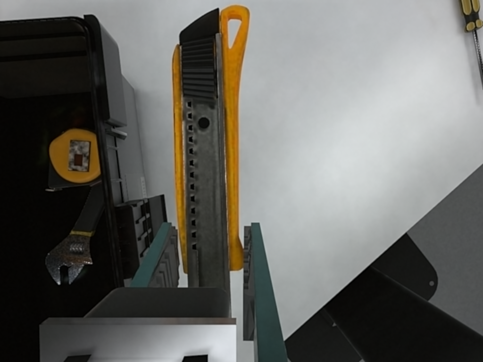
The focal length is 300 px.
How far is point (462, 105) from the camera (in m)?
0.412
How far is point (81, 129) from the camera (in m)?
0.324
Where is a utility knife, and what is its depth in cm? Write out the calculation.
Location: (196, 62)
Edge pixels: (174, 159), (238, 161)
Size in pixels = sqrt((238 - 174)^2 + (161 - 159)^2) = 64 px
Real size: about 2.9 cm
Distance from the camera = focal length * real size / size in pixels = 300 * 2.9 / 64 = 13.6 cm
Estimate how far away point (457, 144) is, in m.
0.414
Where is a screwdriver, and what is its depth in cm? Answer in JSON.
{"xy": [473, 25], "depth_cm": 39.2}
